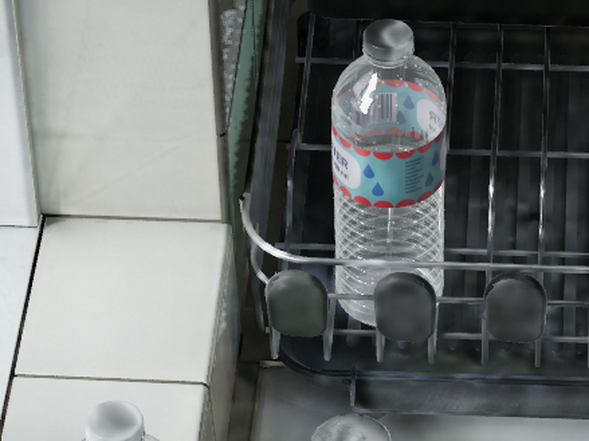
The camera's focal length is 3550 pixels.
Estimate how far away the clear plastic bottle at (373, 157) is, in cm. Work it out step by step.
True size ≈ 6.3 cm
Endpoints: (332, 157), (445, 157)
Size in pixels = 445 − 332 = 113 px
Distance from the camera = focal length × true size ÷ size in pixels = 3550 × 6.3 ÷ 113 = 197.9 cm
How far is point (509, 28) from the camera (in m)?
2.33
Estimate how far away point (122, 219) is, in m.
2.08
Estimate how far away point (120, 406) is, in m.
1.70
